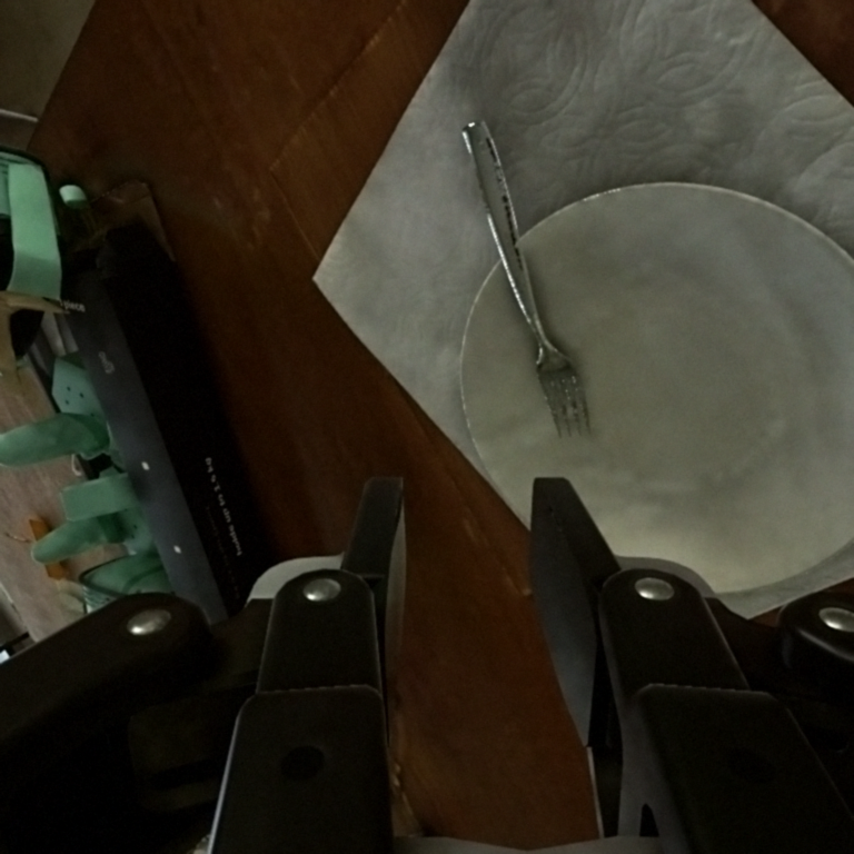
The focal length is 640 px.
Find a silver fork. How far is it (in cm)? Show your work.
Pixel: (490, 188)
Opposite edges: (467, 125), (580, 434)
Apparent size = √((580 - 467)² + (434 - 125)²) = 329 px
Real size ≈ 18.0 cm
Depth = focal length × real size / apparent size = 640 × 18.0 / 329 = 35.0 cm
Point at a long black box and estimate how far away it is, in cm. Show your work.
Pixel: (169, 394)
Opposite edges: (108, 422), (215, 388)
Apparent size = √((215 - 108)² + (422 - 388)²) = 112 px
Real size ≈ 10.1 cm
Depth = focal length × real size / apparent size = 640 × 10.1 / 112 = 57.7 cm
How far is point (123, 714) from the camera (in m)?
0.061
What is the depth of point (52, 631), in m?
1.144
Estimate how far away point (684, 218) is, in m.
0.288
